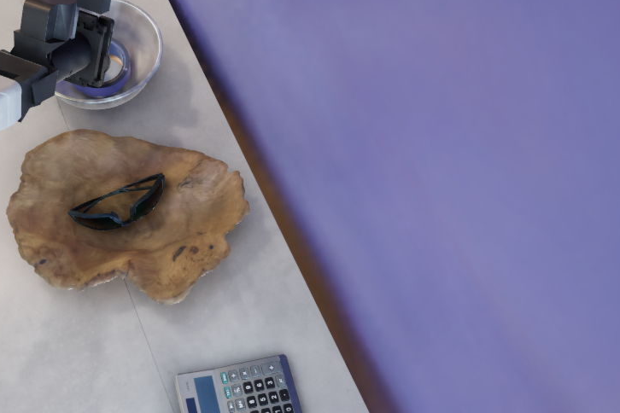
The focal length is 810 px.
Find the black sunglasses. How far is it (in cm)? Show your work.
Position in the image: (158, 186)
Opposite edges: (80, 224), (163, 189)
Apparent span = √((163 − 80)² + (224 − 189)²) = 90 px
Real span ≈ 12.1 cm
Depth = focal length × real span / apparent span = 810 × 12.1 / 90 = 108.9 cm
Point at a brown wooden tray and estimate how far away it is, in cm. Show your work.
Position in the image: (205, 199)
Opposite edges: (10, 198), (225, 234)
Apparent span = √((225 − 10)² + (234 − 198)²) = 218 px
Real span ≈ 28.9 cm
Depth = focal length × real span / apparent span = 810 × 28.9 / 218 = 107.4 cm
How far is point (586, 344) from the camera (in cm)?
57.9
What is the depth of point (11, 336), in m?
1.03
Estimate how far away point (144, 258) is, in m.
1.06
